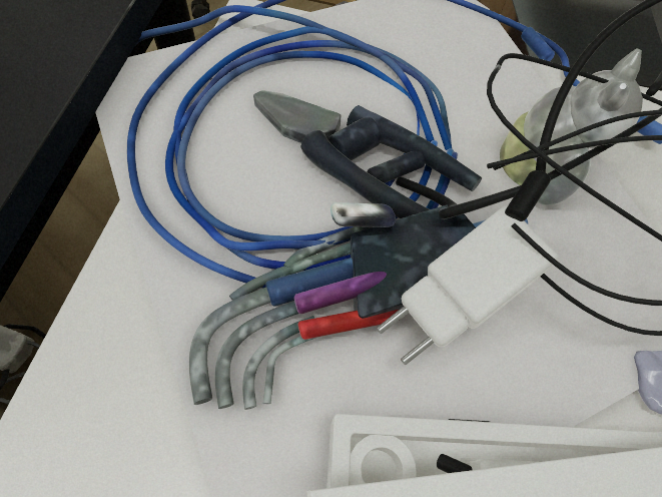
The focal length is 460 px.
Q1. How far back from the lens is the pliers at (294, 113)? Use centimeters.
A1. about 30.9 centimeters

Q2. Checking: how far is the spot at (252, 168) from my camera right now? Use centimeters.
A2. about 30.1 centimeters

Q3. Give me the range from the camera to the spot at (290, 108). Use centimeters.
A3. about 31.2 centimeters

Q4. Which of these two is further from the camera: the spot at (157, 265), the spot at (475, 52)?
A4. the spot at (475, 52)

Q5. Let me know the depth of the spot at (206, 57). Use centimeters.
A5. about 34.6 centimeters

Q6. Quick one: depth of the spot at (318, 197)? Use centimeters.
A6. about 29.3 centimeters

